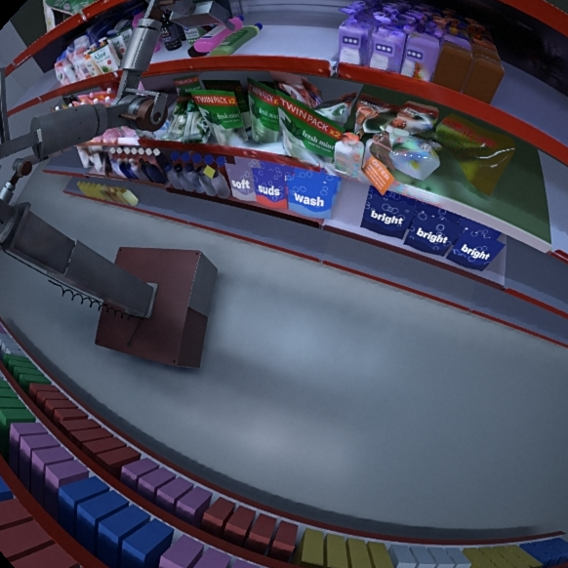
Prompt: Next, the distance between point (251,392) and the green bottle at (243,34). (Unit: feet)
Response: 5.2 ft

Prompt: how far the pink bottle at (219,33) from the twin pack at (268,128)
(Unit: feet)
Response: 1.3 ft

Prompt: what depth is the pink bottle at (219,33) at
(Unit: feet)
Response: 2.0 ft

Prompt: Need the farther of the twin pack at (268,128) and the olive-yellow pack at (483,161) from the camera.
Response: The twin pack

